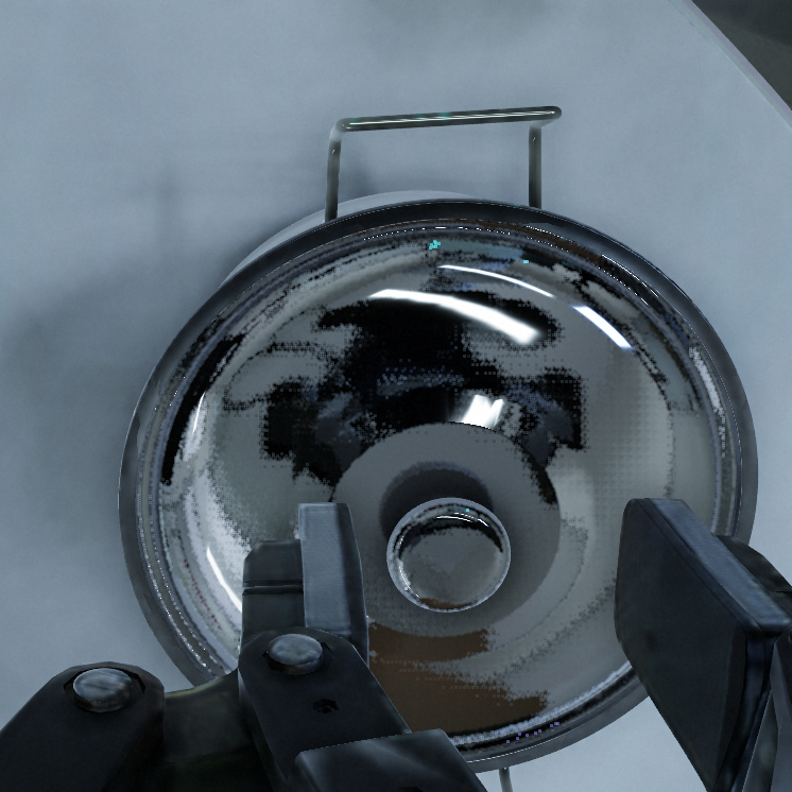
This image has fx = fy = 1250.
Gripper needs to go left or right to reach the small low steel pot at (366, 213)?
Left, as far as I can tell.
What's the spacing between the jaw tips and the point at (618, 683)?
Approximately 0.054 m.
What's the approach-axis offset to the small low steel pot at (366, 213) from the fingertips?
0.025 m more.
